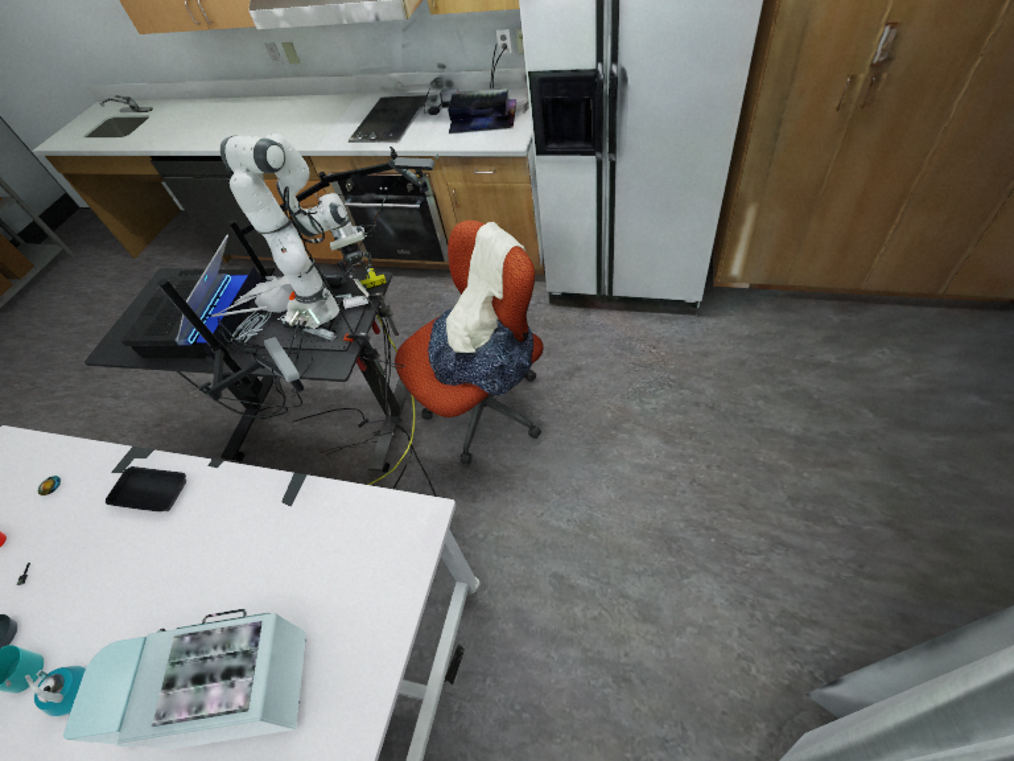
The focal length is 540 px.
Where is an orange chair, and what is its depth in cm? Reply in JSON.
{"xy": [428, 393], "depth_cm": 229.0}
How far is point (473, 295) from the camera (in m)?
2.25
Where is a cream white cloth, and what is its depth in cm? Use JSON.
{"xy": [464, 334], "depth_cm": 218.7}
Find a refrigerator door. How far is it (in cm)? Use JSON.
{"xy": [660, 42], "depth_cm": 197.6}
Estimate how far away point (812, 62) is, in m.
2.06
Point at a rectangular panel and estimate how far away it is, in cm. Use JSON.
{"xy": [213, 686], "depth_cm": 120.3}
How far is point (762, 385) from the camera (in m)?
2.66
